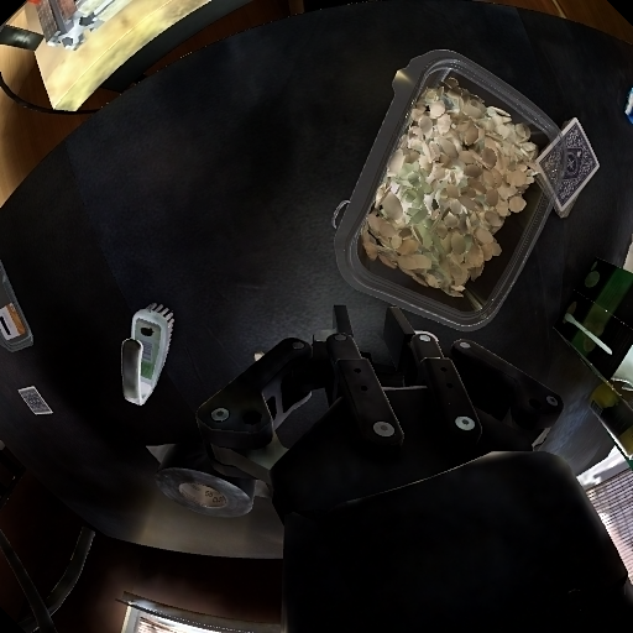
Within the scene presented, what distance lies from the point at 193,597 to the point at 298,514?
5.403 ft

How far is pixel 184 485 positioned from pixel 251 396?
42.1 centimetres

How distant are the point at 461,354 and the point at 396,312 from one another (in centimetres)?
5.0

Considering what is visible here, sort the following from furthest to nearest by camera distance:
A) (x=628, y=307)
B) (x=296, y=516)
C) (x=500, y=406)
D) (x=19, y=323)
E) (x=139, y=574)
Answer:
(x=139, y=574) > (x=19, y=323) > (x=628, y=307) > (x=500, y=406) > (x=296, y=516)

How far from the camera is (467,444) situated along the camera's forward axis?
0.070 metres

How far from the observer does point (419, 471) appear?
6.6 cm

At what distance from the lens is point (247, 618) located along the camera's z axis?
76.2cm

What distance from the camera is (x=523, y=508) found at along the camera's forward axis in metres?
0.029

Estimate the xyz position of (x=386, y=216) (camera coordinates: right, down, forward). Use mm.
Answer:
(52, -74, 206)

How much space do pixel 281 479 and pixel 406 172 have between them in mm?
198

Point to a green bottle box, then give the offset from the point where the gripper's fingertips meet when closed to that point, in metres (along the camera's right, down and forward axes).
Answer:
[611, 327], offset (0.281, 0.009, 0.028)

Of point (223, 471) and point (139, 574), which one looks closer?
point (223, 471)

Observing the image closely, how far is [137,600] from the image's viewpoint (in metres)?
0.820

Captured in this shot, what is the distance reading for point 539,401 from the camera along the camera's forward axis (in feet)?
0.276

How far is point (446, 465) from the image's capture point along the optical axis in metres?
0.067

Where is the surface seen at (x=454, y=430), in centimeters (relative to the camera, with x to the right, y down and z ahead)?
(3.8, 3.2, 7.1)

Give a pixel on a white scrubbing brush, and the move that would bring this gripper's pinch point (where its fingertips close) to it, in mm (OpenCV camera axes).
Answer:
(151, 338), offset (-192, 19, 90)

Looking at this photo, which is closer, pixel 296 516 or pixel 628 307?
pixel 296 516

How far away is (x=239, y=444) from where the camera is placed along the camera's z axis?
0.079 m
